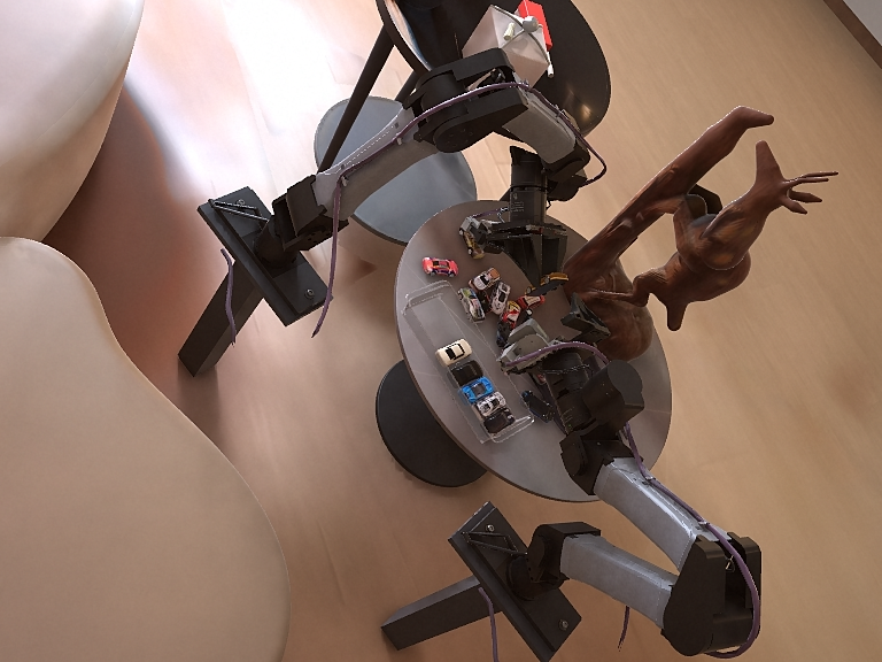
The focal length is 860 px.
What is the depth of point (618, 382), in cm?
110.6
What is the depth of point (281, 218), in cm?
125.5
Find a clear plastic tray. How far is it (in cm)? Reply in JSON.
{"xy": [442, 323], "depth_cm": 143.2}
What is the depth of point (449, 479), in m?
1.758
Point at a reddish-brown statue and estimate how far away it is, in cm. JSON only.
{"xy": [710, 248], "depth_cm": 134.6}
